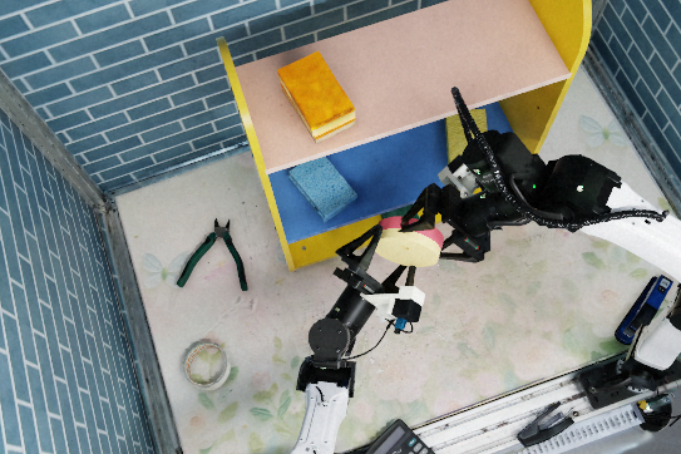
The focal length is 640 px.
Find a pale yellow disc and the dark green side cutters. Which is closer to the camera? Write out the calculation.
Pale yellow disc: at (406, 250), depth ≈ 96.4 cm
Dark green side cutters: at (211, 238), depth ≈ 135.5 cm
Comparison: 96.4 < 135.5
Answer: pale yellow disc
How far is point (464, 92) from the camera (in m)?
0.971
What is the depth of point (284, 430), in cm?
122.7
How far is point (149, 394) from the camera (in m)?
1.319
